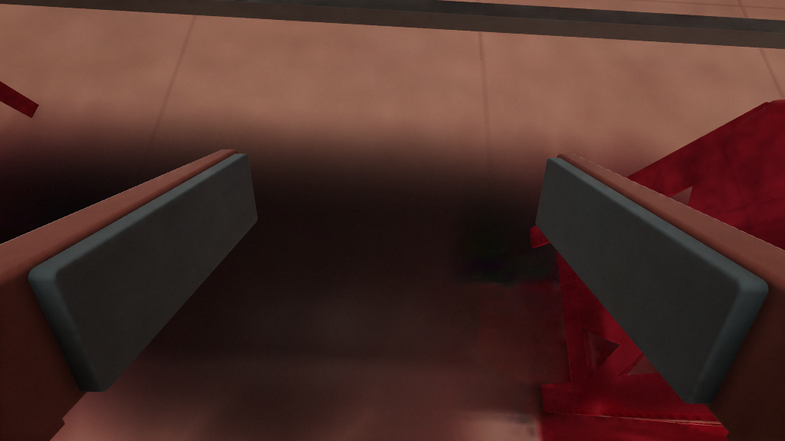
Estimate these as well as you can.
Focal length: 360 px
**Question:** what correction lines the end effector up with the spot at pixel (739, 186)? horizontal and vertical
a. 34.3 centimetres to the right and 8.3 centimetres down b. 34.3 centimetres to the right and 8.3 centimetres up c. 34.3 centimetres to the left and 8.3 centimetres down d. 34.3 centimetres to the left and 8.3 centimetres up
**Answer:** a

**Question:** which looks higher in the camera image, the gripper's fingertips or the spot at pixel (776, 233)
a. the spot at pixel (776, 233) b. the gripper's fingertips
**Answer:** b

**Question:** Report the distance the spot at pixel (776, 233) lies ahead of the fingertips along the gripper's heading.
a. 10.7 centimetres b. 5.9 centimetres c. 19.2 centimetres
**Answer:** c

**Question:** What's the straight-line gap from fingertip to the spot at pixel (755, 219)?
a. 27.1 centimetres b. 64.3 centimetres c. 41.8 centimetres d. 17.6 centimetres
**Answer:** c

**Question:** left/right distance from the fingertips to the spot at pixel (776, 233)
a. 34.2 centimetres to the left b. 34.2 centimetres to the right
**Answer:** b

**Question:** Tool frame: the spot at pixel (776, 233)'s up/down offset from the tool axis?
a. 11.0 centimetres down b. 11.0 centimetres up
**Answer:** a

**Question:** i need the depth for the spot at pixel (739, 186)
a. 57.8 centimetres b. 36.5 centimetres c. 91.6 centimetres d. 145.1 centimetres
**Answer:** b

